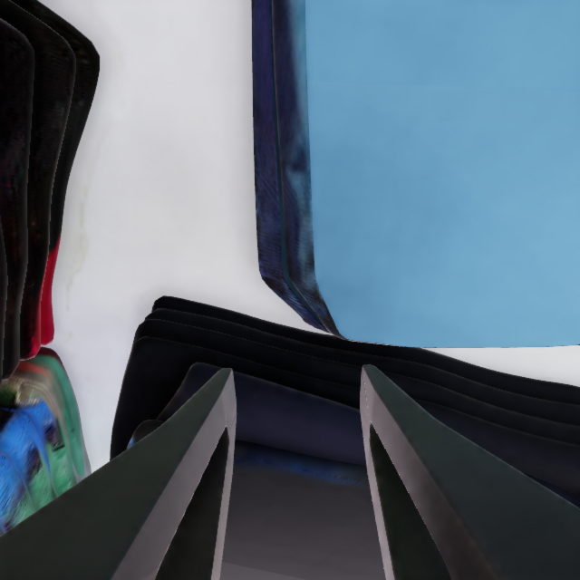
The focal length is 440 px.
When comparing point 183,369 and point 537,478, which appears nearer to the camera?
point 183,369

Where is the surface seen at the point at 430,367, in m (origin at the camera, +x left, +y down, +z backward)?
(-0.065, 0.036, -0.206)

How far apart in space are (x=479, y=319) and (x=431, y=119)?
83mm

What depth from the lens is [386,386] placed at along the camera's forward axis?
0.095 meters

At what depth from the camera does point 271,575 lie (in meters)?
0.219

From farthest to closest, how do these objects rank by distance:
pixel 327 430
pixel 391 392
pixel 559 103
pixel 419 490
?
1. pixel 327 430
2. pixel 559 103
3. pixel 391 392
4. pixel 419 490

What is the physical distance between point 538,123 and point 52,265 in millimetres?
171

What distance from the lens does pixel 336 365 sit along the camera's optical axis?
0.187 meters

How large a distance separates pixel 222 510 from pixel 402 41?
0.115 m

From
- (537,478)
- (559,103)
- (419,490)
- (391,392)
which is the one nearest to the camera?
(419,490)

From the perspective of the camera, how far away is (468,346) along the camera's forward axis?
178 millimetres

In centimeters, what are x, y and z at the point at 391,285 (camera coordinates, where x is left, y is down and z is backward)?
(-3.6, -0.2, -15.8)

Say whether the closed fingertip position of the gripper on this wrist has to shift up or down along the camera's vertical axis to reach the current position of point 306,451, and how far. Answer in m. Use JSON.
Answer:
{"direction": "down", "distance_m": 0.036}

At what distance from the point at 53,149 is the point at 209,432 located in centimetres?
10.1

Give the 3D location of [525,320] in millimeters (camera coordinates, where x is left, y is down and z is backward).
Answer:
(-88, 11, -167)

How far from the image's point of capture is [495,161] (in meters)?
0.125

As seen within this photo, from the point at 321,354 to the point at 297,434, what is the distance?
0.041m

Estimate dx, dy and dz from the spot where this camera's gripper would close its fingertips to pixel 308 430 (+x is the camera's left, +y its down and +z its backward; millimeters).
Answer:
(-5, 26, -44)

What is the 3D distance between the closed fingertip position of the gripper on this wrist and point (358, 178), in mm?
62

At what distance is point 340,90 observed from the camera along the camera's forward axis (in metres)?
0.114

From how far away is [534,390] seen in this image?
22.3cm

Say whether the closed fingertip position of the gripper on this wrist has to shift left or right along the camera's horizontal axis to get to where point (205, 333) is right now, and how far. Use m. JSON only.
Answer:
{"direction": "left", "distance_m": 0.036}

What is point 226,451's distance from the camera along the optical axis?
0.102 metres

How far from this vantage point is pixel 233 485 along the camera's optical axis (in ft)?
0.550

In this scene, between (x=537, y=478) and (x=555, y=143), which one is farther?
(x=537, y=478)

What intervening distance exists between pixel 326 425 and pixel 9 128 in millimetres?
132

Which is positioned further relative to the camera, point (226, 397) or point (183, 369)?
point (183, 369)
